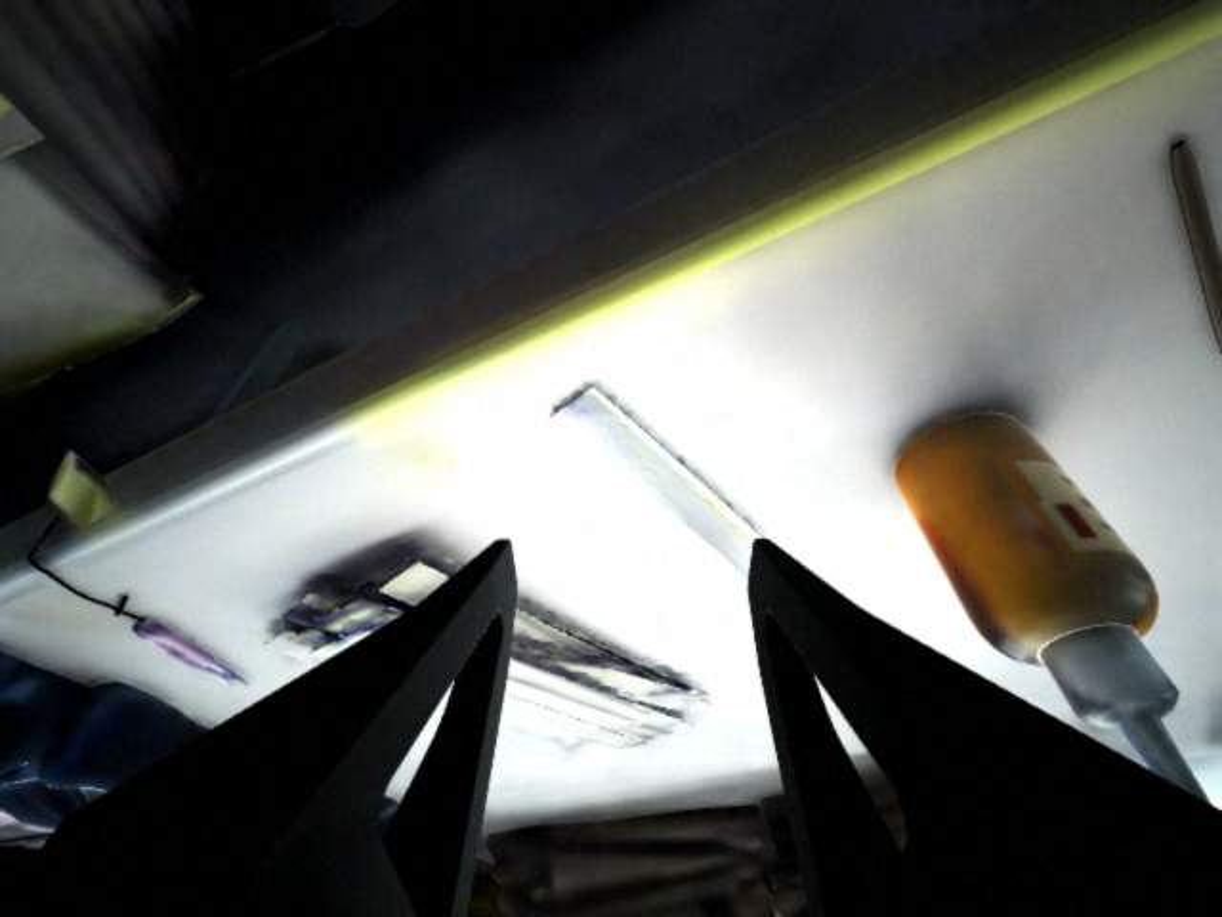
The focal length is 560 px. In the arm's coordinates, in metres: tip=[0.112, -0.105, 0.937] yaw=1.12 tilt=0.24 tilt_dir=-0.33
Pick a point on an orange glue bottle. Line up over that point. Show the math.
Orange glue bottle: pixel (980, 465)
Spot straight below the gripper: (601, 3)
Error right in the image ≈ 0.164 m
Error up in the image ≈ -0.088 m
Image right, in the arm's axes = (cos(yaw), sin(yaw)) = (cos(1.12), sin(1.12)) = (0.436, 0.900)
Image up, in the arm's axes = (-sin(yaw), cos(yaw)) = (-0.900, 0.436)
Move = error right * image right + error up * image up = 0.164 * (0.436, 0.900) + (-0.088) * (-0.900, 0.436) = (0.151, 0.109) m
Target = tip + move = (0.112, -0.105) + (0.151, 0.109) = (0.263, 0.004) m
Length of the move = sqrt(0.151^2 + 0.109^2) = 0.186 m
Lined up already (within 0.02 m)? 0.186 >= 0.02, so no
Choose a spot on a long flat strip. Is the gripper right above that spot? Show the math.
Long flat strip: pixel (642, 463)
Spot straight below the gripper: (601, 3)
Error right in the image ≈ 0.012 m
Error up in the image ≈ -0.112 m
Image right, in the arm's axes = (cos(yaw), sin(yaw)) = (cos(1.12), sin(1.12)) = (0.436, 0.900)
Image up, in the arm's axes = (-sin(yaw), cos(yaw)) = (-0.900, 0.436)
Move = error right * image right + error up * image up = 0.012 * (0.436, 0.900) + (-0.112) * (-0.900, 0.436) = (0.106, -0.038) m
Target = tip + move = (0.112, -0.105) + (0.106, -0.038) = (0.218, -0.143) m
Length of the move = sqrt(0.106^2 + (-0.038)^2) = 0.113 m
Lined up (within 0.02 m)? 0.113 >= 0.02, so no
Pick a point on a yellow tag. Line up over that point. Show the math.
Yellow tag: pixel (75, 482)
Spot straight below the gripper: (601, 3)
Error right in the image ≈ -0.312 m
Error up in the image ≈ -0.131 m
Image right, in the arm's axes = (cos(yaw), sin(yaw)) = (cos(1.12), sin(1.12)) = (0.436, 0.900)
Image up, in the arm's axes = (-sin(yaw), cos(yaw)) = (-0.900, 0.436)
Move = error right * image right + error up * image up = -0.312 * (0.436, 0.900) + (-0.131) * (-0.900, 0.436) = (-0.018, -0.338) m
Target = tip + move = (0.112, -0.105) + (-0.018, -0.338) = (0.094, -0.443) m
Length of the move = sqrt((-0.018)^2 + (-0.338)^2) = 0.338 m
Lined up already (within 0.02 m)? 0.338 >= 0.02, so no
